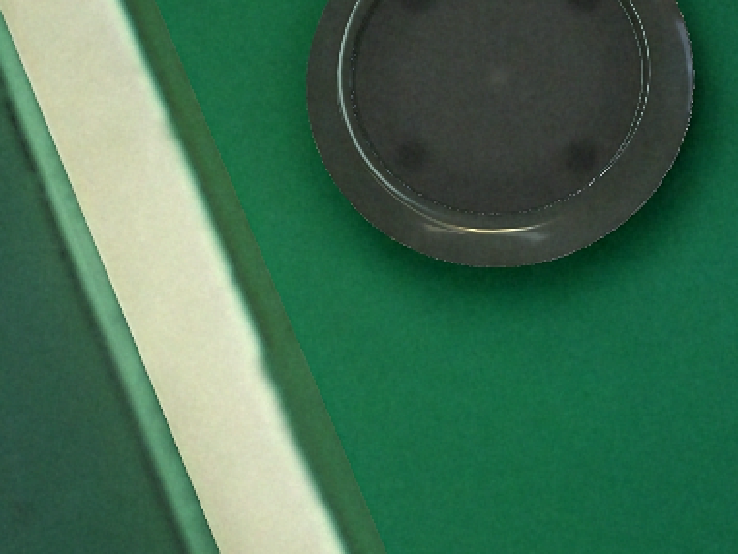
Need depth of the spot at (326,130) from the camera. In centimetres, please.
Answer: 109.9cm
What distance separates the spot at (374,355) from the camera in centimetres?
Answer: 109.6cm
How much distance lies between the spot at (396,500) and the spot at (578,413), point to point in centimetres?
Answer: 4.5cm
